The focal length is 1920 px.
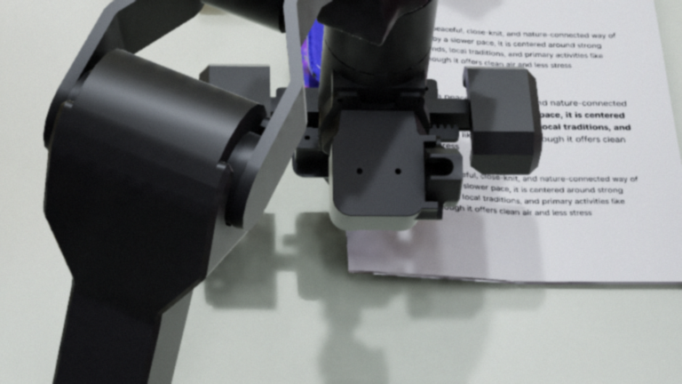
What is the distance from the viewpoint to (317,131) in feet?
3.425

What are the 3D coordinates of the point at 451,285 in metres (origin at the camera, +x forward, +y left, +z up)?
(1.124, -0.065, -0.055)

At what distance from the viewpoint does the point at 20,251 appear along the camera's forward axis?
1121mm

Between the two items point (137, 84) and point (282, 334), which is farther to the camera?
point (282, 334)

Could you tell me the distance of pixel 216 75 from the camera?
104.6 centimetres

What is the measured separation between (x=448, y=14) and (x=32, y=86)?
269 millimetres

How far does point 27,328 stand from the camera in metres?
1.091

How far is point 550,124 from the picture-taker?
1.191 metres

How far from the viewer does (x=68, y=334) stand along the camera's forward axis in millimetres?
748

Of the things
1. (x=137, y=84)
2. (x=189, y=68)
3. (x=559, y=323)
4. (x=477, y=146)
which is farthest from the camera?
(x=189, y=68)

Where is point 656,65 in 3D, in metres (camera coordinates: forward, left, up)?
(1.224, -0.202, 0.081)

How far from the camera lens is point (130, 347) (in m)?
0.740

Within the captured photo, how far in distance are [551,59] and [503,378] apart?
9.27 inches

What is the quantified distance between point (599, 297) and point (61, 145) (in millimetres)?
503

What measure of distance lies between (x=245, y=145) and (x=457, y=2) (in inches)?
22.15

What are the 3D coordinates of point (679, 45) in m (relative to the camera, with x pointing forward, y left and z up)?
(1.242, -0.220, 0.095)

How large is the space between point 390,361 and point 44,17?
32.9 cm

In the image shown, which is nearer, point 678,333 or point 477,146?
point 477,146

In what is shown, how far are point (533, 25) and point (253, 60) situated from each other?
183 millimetres

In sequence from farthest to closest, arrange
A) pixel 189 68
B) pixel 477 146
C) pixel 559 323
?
1. pixel 189 68
2. pixel 559 323
3. pixel 477 146

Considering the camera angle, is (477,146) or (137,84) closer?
(137,84)

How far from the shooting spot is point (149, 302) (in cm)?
72.5

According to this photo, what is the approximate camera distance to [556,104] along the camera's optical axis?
1201 millimetres
